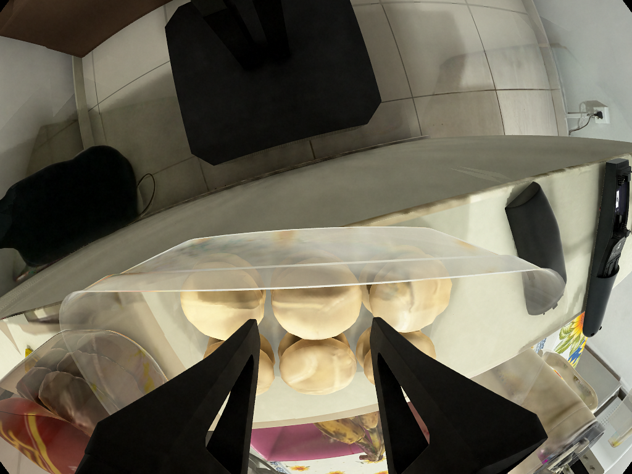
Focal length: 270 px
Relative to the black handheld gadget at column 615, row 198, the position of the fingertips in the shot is lower.
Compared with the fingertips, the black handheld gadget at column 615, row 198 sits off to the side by 24.0 centimetres to the right.
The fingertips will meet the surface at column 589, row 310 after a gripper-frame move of 26.9 centimetres to the right, 5.1 centimetres down and 2.6 centimetres forward.
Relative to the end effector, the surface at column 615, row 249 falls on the right.
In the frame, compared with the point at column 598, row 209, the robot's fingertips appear lower.
